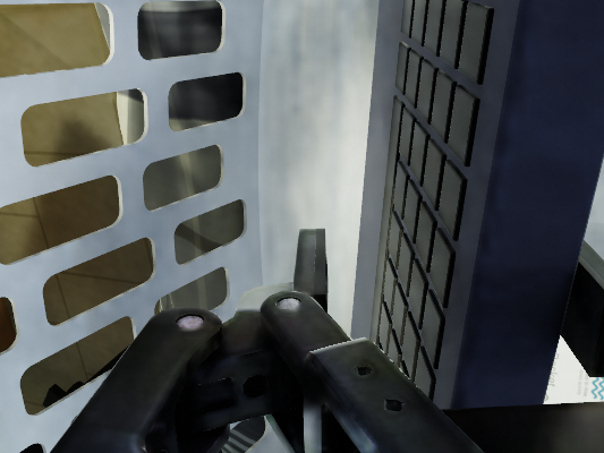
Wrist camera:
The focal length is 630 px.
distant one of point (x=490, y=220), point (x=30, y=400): point (x=30, y=400)
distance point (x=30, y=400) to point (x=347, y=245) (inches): 71.1
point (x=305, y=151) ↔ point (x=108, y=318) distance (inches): 5.2
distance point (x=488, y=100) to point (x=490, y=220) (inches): 1.0
